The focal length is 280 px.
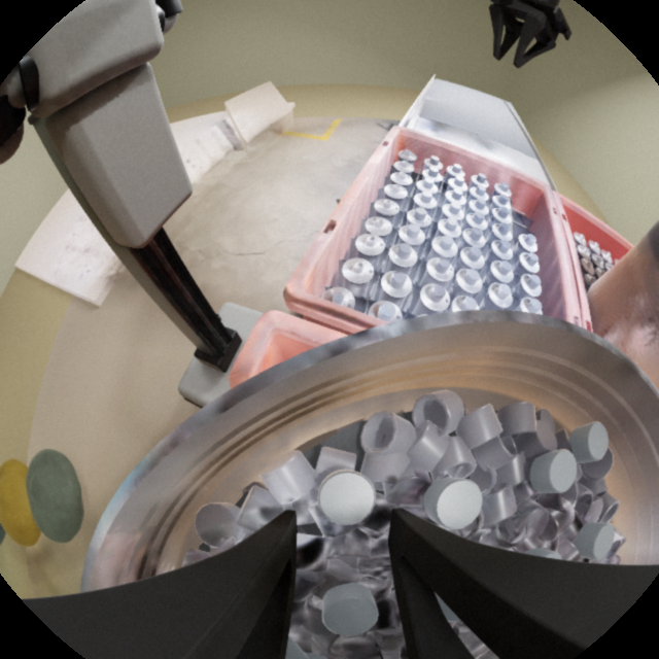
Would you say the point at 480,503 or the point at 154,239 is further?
the point at 154,239

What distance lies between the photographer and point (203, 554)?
65 mm

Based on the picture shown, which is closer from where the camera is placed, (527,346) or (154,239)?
(527,346)

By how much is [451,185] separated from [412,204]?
7.3 centimetres

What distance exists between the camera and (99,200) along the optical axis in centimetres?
28.7

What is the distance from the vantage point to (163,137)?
0.321 m

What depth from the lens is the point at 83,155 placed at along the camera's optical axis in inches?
8.51

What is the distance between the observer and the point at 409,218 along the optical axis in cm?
32.5

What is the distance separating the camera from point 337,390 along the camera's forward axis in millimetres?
71

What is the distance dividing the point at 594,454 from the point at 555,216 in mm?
397

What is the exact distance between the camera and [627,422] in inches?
2.33

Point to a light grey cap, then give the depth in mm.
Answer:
(350, 503), 63 mm

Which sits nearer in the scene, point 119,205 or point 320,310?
point 320,310

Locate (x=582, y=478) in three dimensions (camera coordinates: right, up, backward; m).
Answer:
(0.105, -0.062, -0.072)

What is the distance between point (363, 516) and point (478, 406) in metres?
0.089

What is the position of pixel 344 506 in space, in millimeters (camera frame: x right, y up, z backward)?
(4, -45, -62)

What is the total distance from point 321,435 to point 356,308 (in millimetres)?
152

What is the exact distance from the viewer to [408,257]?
0.294 meters
